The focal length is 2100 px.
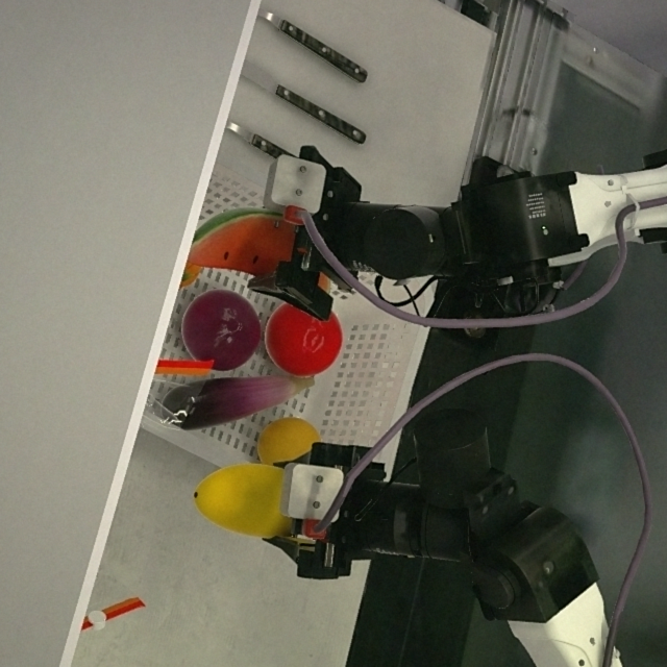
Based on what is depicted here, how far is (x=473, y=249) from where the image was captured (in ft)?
5.535

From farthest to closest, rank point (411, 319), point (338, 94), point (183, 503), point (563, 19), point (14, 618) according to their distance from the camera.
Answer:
point (563, 19)
point (338, 94)
point (183, 503)
point (411, 319)
point (14, 618)

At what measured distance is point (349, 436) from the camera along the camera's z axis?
6.690 ft

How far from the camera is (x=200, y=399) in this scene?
6.433 ft

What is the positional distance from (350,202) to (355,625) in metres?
0.534

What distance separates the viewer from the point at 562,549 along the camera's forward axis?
161.2 cm

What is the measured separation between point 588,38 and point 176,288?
148.8cm

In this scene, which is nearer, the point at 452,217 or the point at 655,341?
the point at 452,217

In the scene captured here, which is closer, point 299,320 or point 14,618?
point 14,618

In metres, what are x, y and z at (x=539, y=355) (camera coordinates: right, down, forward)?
(0.162, 0.018, 1.658)

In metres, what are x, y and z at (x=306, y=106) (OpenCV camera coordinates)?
(-0.027, -0.229, 2.122)

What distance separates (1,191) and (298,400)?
3.062ft

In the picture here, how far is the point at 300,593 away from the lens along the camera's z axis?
2.057m

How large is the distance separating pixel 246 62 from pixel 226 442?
0.381 m

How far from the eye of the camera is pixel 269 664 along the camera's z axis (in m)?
2.027

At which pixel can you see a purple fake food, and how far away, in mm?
(217, 319), 1968 mm

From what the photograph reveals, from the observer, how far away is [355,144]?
216.3 centimetres

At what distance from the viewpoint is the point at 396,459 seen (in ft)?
7.098
